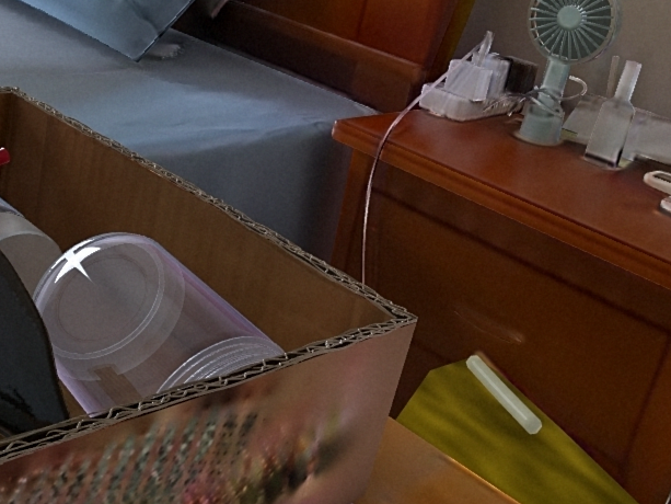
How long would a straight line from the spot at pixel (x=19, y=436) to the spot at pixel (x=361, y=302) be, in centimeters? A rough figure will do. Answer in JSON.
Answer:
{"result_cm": 12}
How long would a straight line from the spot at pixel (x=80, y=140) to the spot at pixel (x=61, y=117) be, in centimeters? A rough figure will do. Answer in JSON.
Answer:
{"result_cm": 2}
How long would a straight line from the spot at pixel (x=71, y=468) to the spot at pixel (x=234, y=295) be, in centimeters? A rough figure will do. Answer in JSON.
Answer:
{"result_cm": 13}
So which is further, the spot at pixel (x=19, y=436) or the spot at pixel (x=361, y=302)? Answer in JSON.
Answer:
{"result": "spot at pixel (x=361, y=302)"}
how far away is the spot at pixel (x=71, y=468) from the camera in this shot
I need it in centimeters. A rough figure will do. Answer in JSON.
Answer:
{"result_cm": 17}
